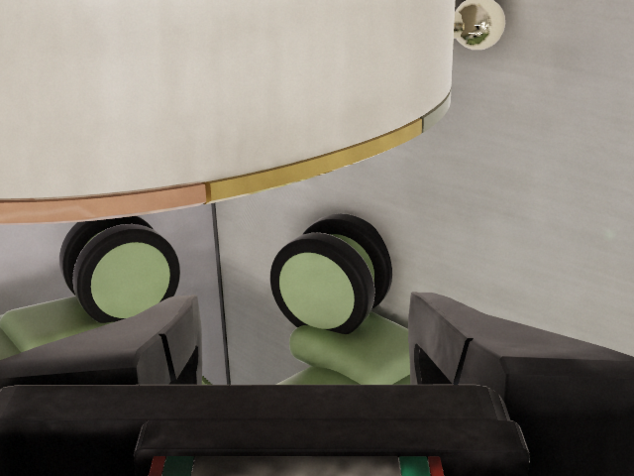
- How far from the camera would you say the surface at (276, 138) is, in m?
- 0.233 meters.
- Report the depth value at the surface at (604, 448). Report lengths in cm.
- 11.9 centimeters.
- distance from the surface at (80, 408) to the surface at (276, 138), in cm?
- 13.7 centimeters.
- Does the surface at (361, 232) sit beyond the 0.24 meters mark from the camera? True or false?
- True.
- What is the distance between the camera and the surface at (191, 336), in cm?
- 16.6 centimeters.
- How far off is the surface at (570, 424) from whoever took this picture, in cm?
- 11.7 centimeters.
